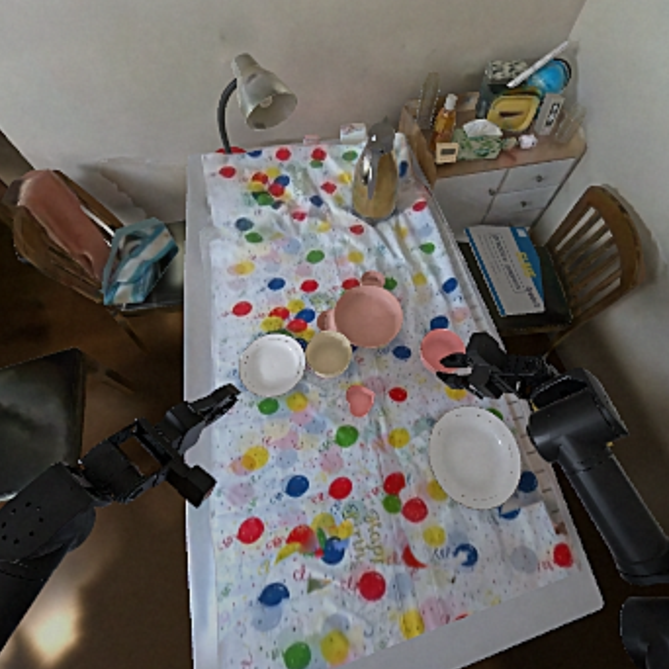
* **the surface at column 554, row 133 depth (mm):** 1214
* **lens-to-surface at column 478, row 163 distance (mm):** 1153
* **front-most of the gold thermos jug seen at column 370, row 194, the workbook seen at column 517, row 286:** gold thermos jug
* **shallower of the striped bag seen at column 153, row 243 and the surface at column 92, row 452:** surface at column 92, row 452
* **the surface at column 36, row 579 z distance from camera (mm):** 582
